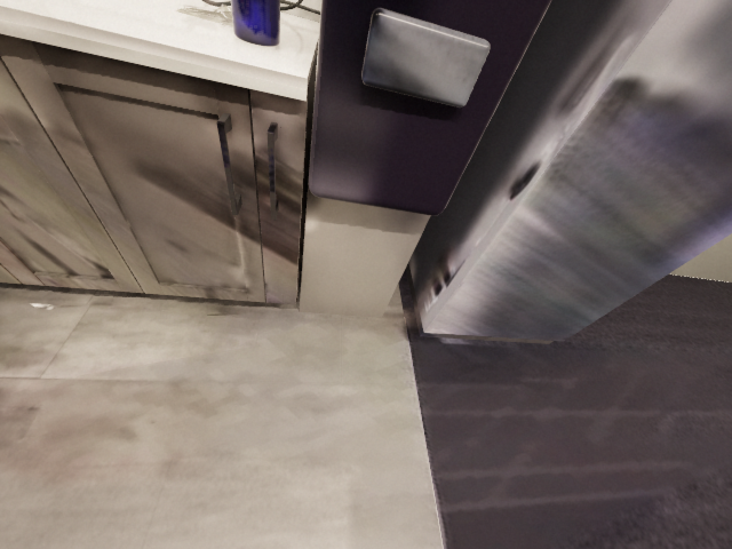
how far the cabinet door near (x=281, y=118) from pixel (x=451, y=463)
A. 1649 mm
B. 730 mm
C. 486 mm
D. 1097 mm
D
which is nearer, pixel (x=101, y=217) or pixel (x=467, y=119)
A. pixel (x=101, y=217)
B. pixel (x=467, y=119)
B
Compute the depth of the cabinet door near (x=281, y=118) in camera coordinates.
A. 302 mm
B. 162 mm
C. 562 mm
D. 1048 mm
C
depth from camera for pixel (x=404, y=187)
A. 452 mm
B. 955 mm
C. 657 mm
C
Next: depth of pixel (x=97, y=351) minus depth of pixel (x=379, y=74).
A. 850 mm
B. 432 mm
B
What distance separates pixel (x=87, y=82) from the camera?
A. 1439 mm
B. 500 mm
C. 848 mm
B
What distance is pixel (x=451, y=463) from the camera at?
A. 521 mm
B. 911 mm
B
